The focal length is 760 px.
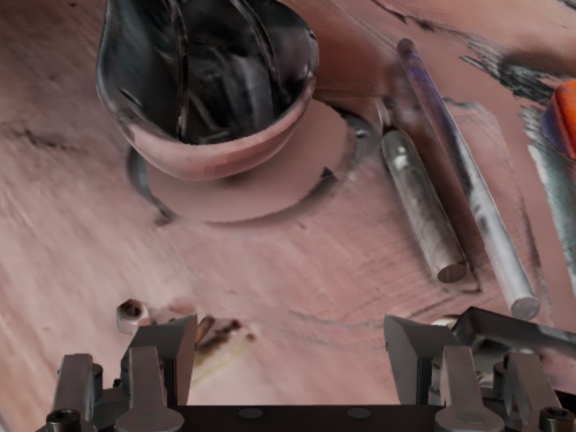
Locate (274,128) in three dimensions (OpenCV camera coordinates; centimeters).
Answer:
(-0.7, -4.6, 40.3)

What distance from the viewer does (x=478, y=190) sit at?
0.439 metres

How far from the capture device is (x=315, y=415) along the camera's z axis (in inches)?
5.49

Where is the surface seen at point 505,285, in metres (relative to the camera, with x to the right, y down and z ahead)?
(0.111, 0.036, 0.390)

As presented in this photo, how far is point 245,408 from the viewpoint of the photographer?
142 millimetres

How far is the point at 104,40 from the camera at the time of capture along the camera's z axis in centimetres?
40.3

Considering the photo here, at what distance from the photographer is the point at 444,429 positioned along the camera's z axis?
12.2cm

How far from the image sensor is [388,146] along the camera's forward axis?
476 millimetres

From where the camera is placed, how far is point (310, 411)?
5.55 inches

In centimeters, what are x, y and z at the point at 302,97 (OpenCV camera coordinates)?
(0.8, -6.6, 42.5)

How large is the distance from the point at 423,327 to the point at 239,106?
0.276 metres

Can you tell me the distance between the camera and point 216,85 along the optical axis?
1.460 feet

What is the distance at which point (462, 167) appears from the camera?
18.01 inches
